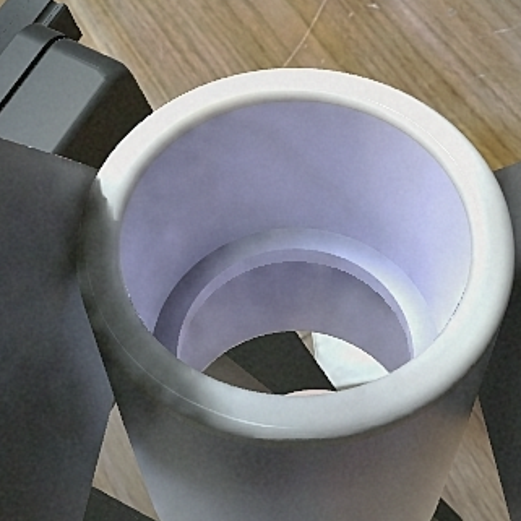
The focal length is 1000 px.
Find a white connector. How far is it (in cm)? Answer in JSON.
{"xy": [341, 195], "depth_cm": 9.5}
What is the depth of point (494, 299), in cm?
7.2
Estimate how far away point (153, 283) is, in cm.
9.1
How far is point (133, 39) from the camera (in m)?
0.522
